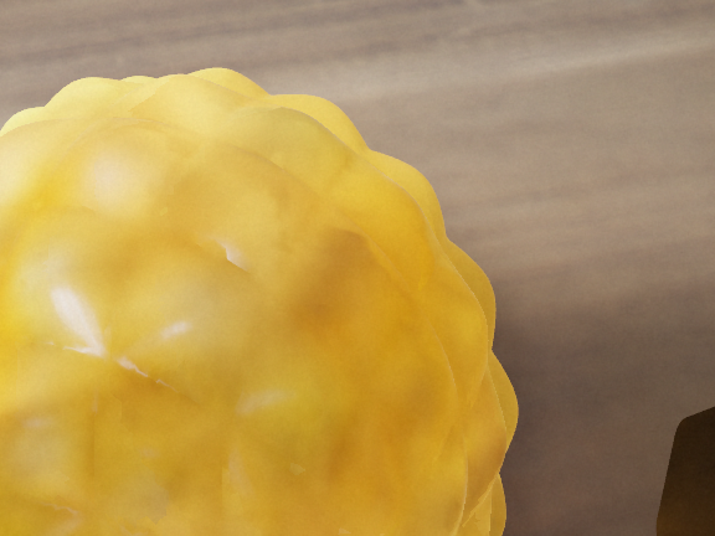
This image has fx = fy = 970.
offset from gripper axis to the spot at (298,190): Right 1 cm / up 1 cm
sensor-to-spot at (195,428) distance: 9 cm
